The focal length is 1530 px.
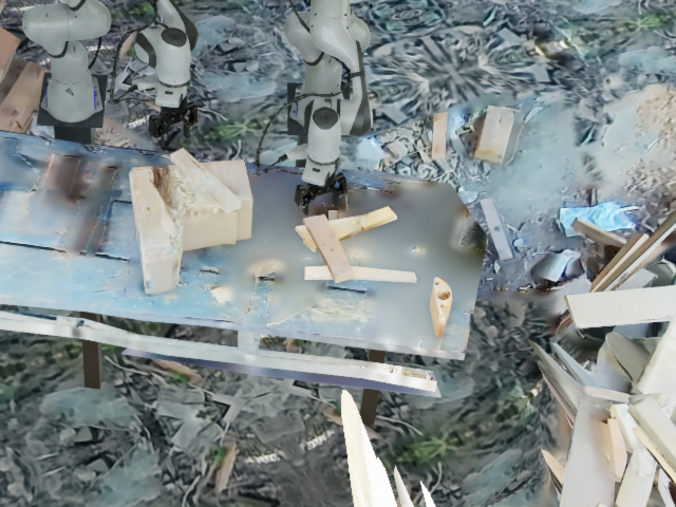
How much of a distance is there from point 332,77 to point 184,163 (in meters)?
0.567

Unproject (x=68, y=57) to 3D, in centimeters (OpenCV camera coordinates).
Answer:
(-79.8, -57.9, 453.5)

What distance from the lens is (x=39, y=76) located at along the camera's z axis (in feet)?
18.588

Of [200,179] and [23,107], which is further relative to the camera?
[23,107]

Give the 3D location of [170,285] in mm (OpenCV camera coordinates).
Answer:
(-464, 89, 4253)

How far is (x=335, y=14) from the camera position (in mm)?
4123

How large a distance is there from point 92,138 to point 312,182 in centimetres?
104.7

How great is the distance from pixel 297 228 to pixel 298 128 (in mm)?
442

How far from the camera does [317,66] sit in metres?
4.594

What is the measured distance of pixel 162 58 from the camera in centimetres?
405.8

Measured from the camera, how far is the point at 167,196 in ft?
14.256

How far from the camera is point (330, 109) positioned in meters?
4.078

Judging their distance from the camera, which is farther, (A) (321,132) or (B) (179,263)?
(B) (179,263)

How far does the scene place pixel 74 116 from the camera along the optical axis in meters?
4.688

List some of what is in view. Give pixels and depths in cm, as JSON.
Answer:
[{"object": "long narrow lath", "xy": [407, 276], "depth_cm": 436.3}, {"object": "pinkish board", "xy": [330, 245], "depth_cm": 440.3}]

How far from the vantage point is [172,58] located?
404.5 cm

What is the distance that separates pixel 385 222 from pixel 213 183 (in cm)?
53.6
